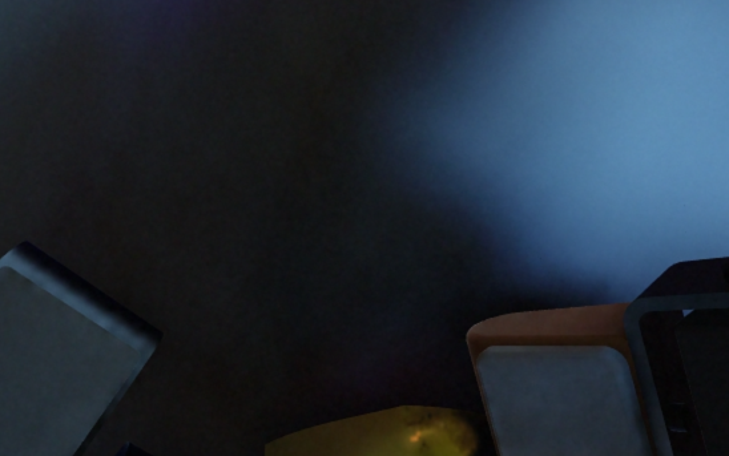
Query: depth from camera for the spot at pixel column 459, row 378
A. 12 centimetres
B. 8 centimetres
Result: A.
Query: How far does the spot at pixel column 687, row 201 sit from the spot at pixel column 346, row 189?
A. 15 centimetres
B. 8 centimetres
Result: B.
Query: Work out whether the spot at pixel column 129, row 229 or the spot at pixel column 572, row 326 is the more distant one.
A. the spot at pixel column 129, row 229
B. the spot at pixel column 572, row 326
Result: A.
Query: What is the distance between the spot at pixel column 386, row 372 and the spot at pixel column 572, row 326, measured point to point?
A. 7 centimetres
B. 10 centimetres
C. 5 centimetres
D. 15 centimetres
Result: C.
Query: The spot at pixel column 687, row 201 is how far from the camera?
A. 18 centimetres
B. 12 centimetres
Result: B.
